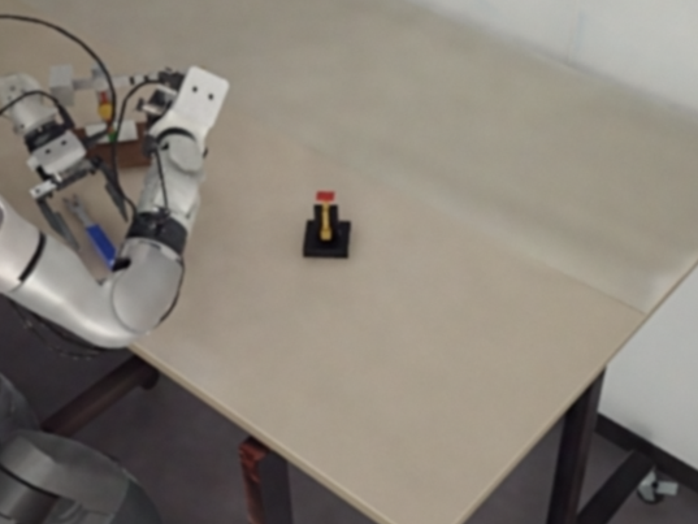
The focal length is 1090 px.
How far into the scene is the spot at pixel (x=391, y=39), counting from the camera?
~1.71 metres
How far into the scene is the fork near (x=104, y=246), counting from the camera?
~1.33 metres
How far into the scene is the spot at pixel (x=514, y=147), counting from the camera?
~1.49 metres
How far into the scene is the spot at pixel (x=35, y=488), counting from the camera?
~1.22 metres
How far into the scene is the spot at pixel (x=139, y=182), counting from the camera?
~1.45 metres
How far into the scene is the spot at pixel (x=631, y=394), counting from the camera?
~1.99 metres
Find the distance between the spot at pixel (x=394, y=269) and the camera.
~1.31 metres
